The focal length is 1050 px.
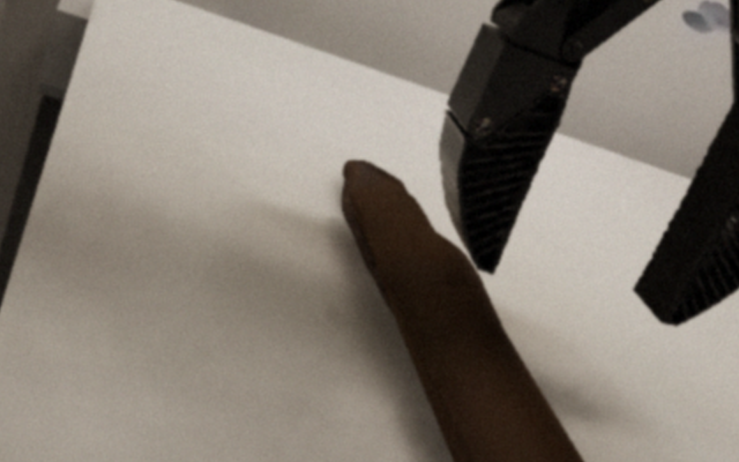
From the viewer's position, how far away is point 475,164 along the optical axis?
1.048 ft

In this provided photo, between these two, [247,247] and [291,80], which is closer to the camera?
[247,247]

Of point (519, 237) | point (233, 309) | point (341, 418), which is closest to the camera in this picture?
point (341, 418)

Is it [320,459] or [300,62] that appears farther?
[300,62]

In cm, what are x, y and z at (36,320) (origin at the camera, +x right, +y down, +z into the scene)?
(-9.2, 2.5, 29.8)

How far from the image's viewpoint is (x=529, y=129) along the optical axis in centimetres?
31.5

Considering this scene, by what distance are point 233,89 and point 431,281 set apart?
0.25m

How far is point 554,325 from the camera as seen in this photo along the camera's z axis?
17.25 inches

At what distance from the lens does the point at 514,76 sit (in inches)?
12.03

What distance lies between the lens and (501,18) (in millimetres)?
314

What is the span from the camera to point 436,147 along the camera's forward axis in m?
0.63

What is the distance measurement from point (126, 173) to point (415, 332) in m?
0.14

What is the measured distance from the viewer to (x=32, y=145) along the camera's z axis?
2.844 ft

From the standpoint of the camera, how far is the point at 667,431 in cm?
38.2

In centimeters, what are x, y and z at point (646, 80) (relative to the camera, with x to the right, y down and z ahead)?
(24.5, -13.4, 92.1)

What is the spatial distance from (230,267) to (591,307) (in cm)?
18.2

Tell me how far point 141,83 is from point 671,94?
554 millimetres
